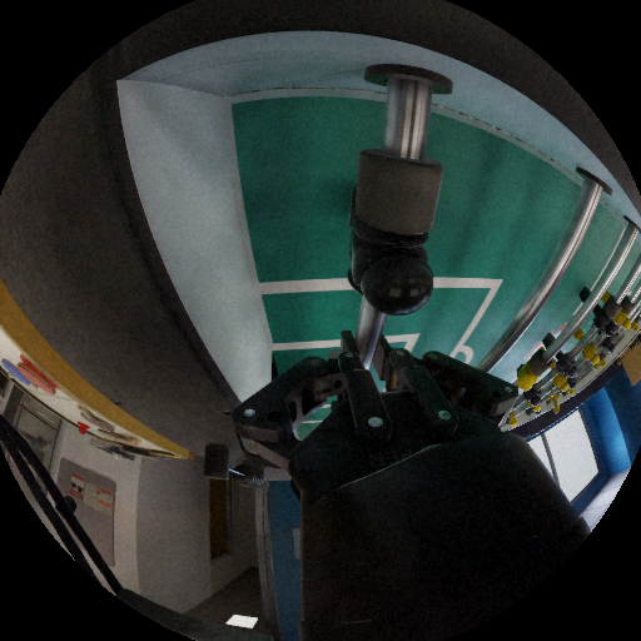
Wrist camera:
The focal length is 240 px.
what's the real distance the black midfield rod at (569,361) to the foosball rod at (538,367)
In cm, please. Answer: ~15.1 cm
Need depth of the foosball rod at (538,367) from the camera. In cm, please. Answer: ~23.2 cm
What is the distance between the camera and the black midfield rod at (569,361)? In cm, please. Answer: ~26.0 cm
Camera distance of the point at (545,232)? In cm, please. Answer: ~16.7 cm
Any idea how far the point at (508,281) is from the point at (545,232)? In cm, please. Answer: ~7.8 cm
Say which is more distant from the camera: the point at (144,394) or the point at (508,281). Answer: The point at (508,281)
